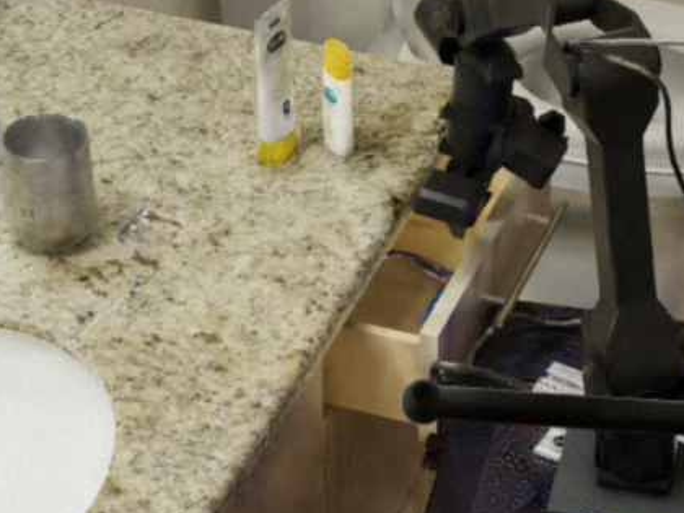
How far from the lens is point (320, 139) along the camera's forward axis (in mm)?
2792

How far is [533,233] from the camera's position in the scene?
113.21 inches

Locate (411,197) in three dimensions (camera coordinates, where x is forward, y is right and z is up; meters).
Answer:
(2.726, 0.067, 0.056)

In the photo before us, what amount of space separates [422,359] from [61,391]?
1.101 feet

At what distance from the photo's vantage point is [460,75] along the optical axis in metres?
2.598

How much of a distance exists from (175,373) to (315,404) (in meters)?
0.224

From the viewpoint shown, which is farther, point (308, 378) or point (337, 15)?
point (337, 15)

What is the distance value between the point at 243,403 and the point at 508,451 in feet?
0.862

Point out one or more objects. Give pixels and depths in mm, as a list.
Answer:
- white tube (274,38): 2693 mm
- grey metal cup (61,162): 2579 mm

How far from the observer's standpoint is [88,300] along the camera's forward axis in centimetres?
258.8

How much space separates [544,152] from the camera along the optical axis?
2.633 m

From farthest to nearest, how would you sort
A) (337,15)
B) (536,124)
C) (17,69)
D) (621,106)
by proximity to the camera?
(337,15), (17,69), (536,124), (621,106)

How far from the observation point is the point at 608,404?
1812mm

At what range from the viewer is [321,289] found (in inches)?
102.26

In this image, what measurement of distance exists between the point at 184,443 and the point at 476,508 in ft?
0.900

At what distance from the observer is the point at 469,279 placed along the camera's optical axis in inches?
105.50

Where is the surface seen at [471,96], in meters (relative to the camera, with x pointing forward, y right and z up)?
(2.601, 0.119, 0.146)

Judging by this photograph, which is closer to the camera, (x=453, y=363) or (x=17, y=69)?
(x=453, y=363)
